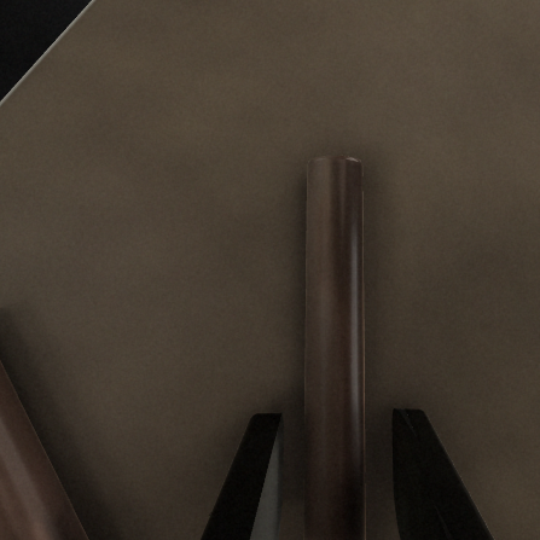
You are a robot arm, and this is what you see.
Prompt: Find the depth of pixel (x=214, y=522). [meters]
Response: 0.050 meters.

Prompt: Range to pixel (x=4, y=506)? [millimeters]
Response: 79 millimeters.

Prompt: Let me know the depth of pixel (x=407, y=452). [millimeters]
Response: 57 millimeters.

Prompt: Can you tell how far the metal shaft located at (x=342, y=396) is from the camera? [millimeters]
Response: 61 millimeters.

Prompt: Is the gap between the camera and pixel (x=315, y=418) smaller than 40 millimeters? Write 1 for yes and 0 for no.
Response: 0

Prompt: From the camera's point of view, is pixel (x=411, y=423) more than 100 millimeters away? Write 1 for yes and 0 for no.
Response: 0

